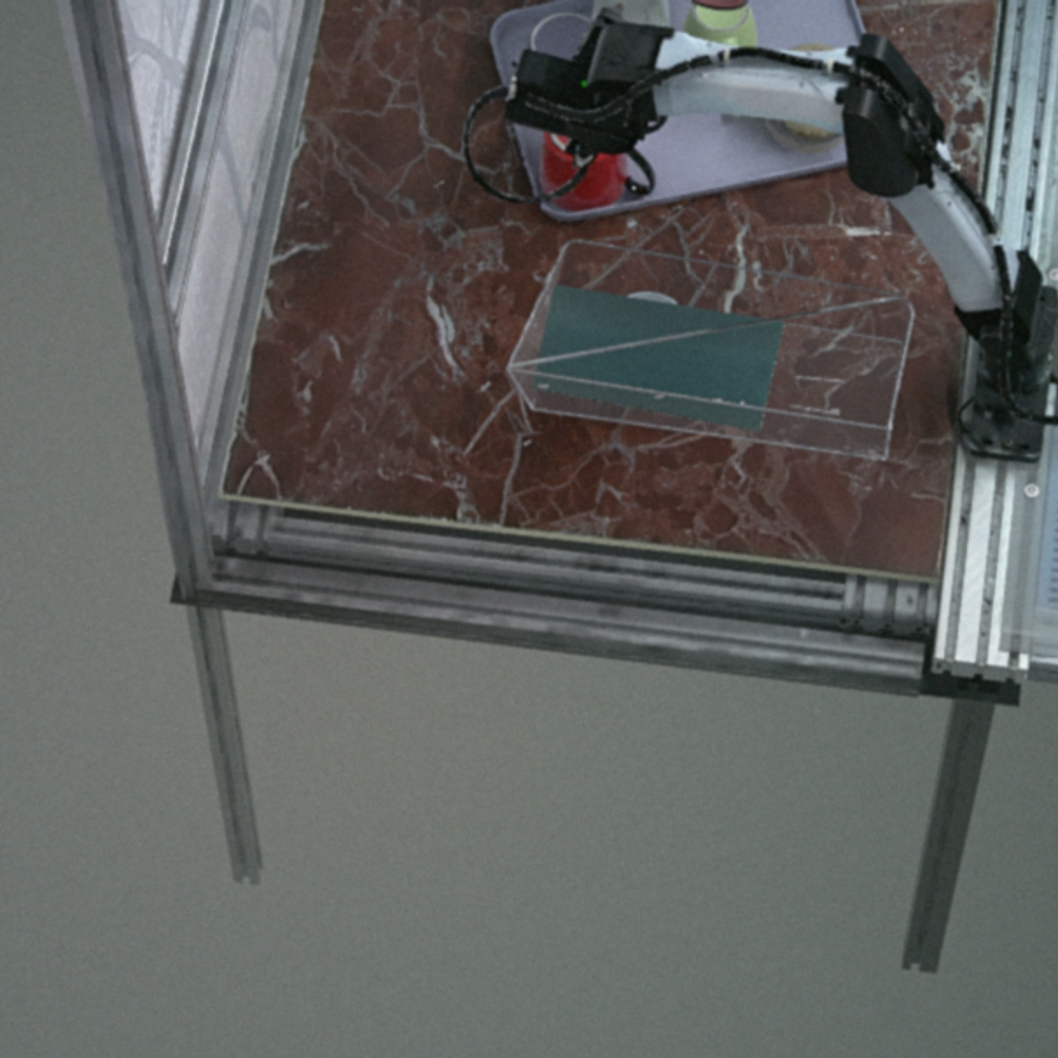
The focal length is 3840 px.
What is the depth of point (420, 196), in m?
3.94
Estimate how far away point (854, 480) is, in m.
3.75
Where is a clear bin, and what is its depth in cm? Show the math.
Location: (840, 322)
Edges: (528, 320), (900, 381)
Span in pixels = √((900 - 528)² + (381 - 320)²) = 377 px
Physical span ≈ 33.4 cm
Depth = focal length × physical span / span in pixels = 3840 × 33.4 / 377 = 340.2 cm
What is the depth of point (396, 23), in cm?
404.0
